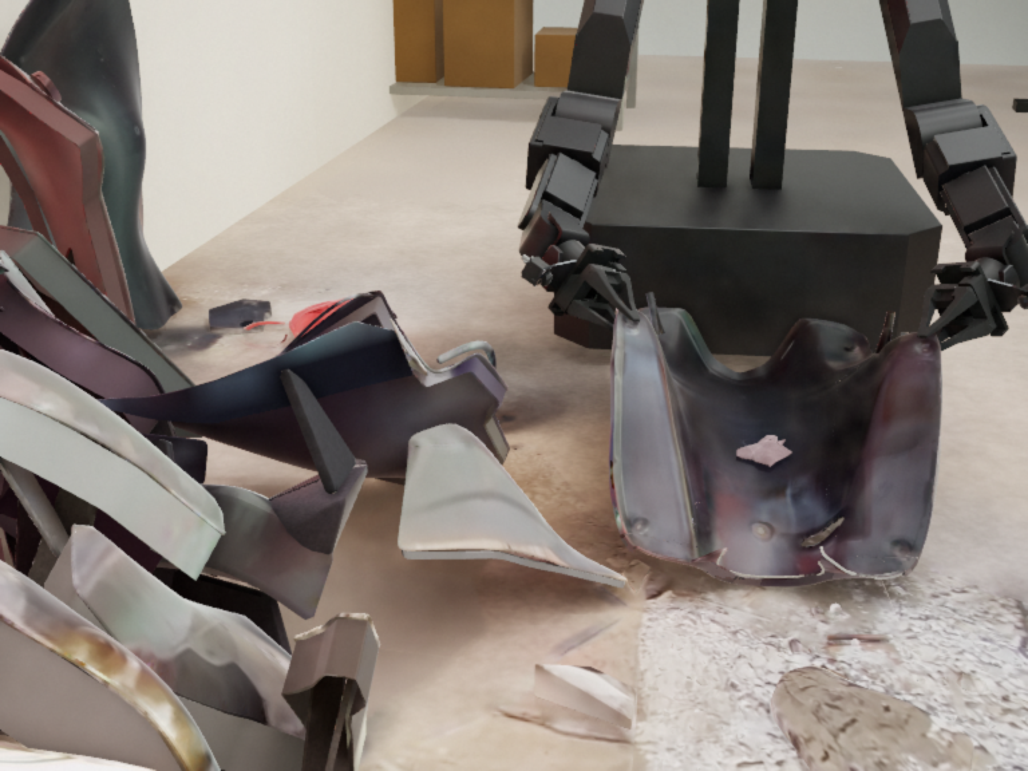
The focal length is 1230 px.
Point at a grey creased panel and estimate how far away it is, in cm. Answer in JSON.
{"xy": [465, 473], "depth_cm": 128.3}
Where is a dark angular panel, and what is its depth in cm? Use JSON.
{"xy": [367, 352], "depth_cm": 122.6}
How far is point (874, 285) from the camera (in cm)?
189.9
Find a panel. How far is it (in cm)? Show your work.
Position in the image: (248, 312)
Edges: (208, 316), (271, 316)
Size in the image = 271 - 208 = 63 px
Physical size ≈ 11.0 cm
Depth = focal length · physical size / size in the image = 1230 · 11.0 / 63 = 214.8 cm
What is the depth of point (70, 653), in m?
0.78
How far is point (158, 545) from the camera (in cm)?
100.3
